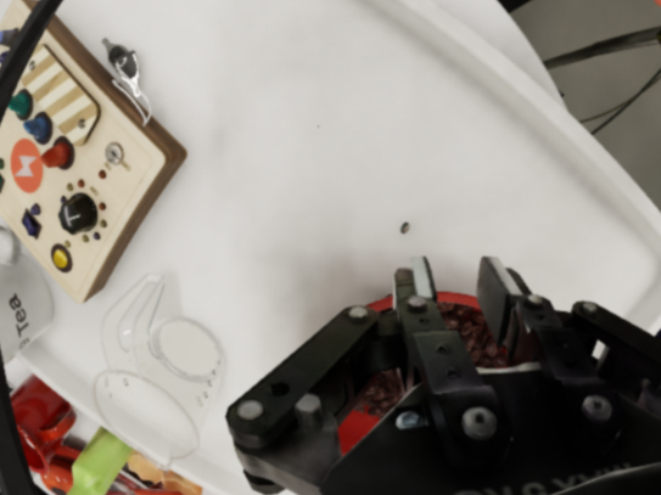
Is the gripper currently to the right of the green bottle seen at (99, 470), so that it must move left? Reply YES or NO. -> YES
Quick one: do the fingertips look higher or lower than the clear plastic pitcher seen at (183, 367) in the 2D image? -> In the 2D image, the fingertips appear higher than the clear plastic pitcher seen at (183, 367).
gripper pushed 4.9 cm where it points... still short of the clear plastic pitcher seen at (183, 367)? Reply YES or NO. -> NO
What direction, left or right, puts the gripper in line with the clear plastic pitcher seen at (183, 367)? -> Left, no doubt.
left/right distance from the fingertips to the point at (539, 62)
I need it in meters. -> I'd say 0.072 m to the right.
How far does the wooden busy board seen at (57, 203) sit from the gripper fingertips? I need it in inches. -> Around 10.4 in to the wooden busy board seen at (57, 203).
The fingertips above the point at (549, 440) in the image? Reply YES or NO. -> YES.
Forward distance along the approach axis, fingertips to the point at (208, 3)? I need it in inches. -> 3.6 in forward.
